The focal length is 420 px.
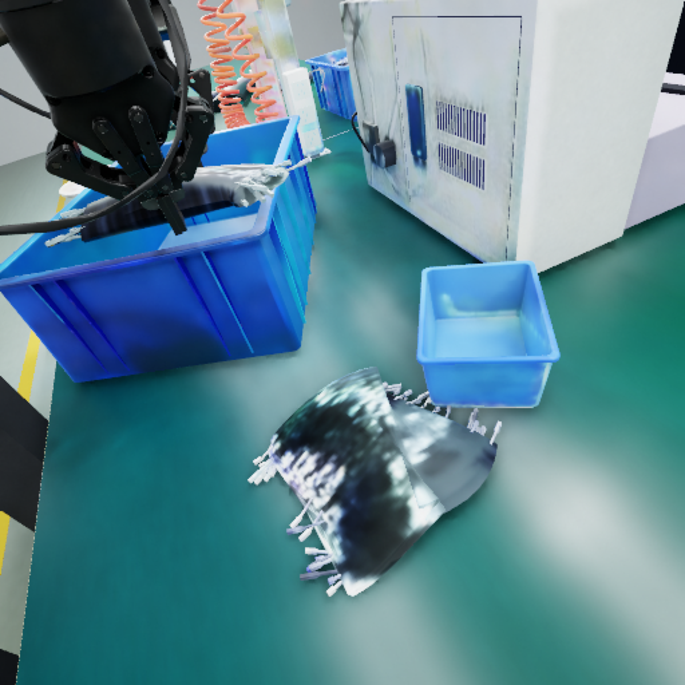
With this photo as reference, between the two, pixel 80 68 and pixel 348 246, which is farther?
pixel 348 246

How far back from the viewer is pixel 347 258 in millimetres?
683

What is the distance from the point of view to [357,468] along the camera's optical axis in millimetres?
374

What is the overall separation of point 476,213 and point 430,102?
15.4cm

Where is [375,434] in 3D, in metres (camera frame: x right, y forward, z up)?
(0.030, 0.388, -0.084)

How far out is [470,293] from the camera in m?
0.489

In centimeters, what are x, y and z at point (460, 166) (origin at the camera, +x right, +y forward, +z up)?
(15.0, 53.8, 22.3)

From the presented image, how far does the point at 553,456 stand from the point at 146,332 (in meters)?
0.461

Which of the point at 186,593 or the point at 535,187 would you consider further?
the point at 535,187

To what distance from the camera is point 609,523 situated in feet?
1.059

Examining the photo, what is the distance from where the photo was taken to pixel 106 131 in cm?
29.6

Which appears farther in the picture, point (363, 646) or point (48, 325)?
point (48, 325)

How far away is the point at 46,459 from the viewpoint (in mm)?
489

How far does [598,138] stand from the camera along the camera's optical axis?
454 mm

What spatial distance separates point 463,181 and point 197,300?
364 mm

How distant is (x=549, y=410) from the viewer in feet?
1.330

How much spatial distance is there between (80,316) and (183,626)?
1.173 feet
